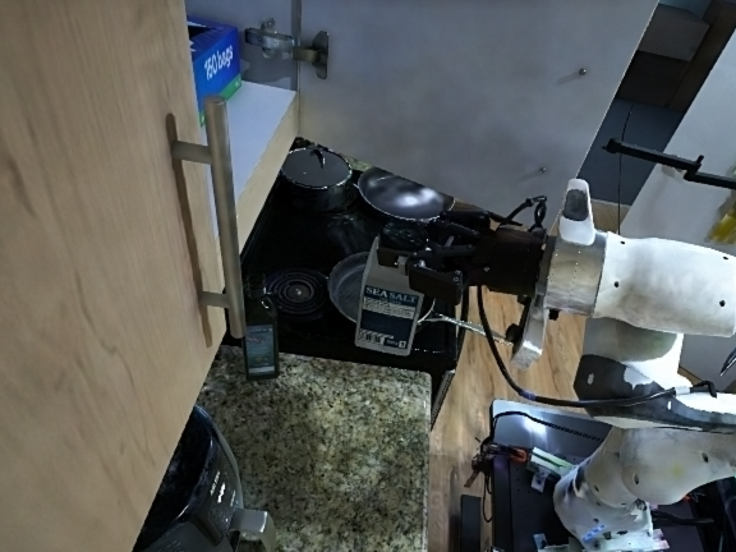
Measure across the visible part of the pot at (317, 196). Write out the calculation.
Real span ≈ 19.8 cm
Opposite edges: (280, 190), (347, 194)
Span in the image = √((347 − 280)² + (194 − 190)²) = 67 px
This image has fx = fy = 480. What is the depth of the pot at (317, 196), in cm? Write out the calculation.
Depth = focal length × real span / span in the image = 480 × 19.8 / 67 = 141.9 cm
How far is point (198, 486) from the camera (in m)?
0.61
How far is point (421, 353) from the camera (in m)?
1.16
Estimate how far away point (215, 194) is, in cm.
30.0
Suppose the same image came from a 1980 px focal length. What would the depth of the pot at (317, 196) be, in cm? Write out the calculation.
Depth = focal length × real span / span in the image = 1980 × 19.8 / 67 = 585.1 cm
